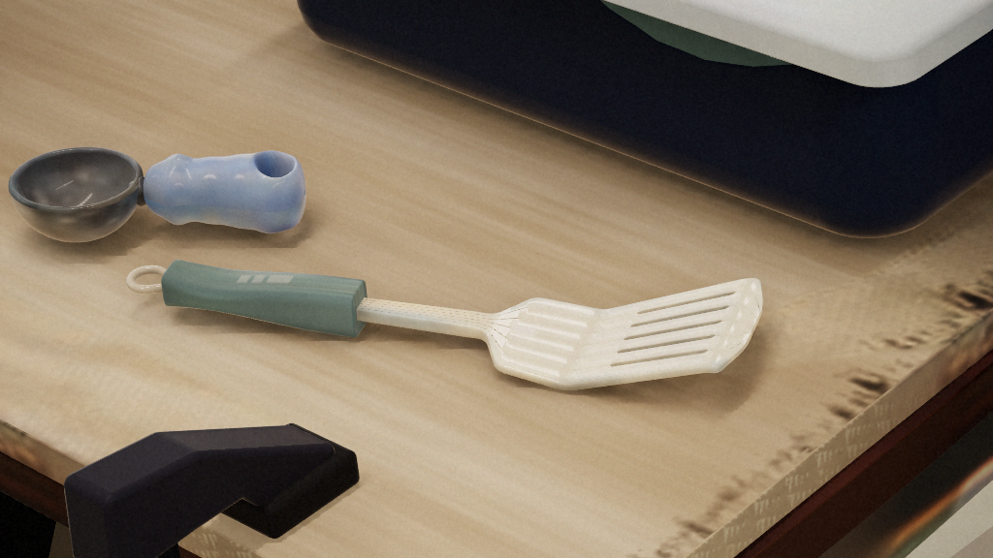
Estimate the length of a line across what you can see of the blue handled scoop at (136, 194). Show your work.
Physical size: about 8.7 cm
Edge pixels: (9, 194), (306, 194)
Size in the image = 306 - 9 = 297 px
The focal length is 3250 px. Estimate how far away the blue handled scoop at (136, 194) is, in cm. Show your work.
Depth = focal length * physical size / size in the image = 3250 * 8.7 / 297 = 95.2 cm
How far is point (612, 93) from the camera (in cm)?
94.8
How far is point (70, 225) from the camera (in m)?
0.946
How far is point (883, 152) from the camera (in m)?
0.892
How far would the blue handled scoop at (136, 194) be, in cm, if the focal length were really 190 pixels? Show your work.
Depth = focal length * physical size / size in the image = 190 * 8.7 / 297 = 5.6 cm
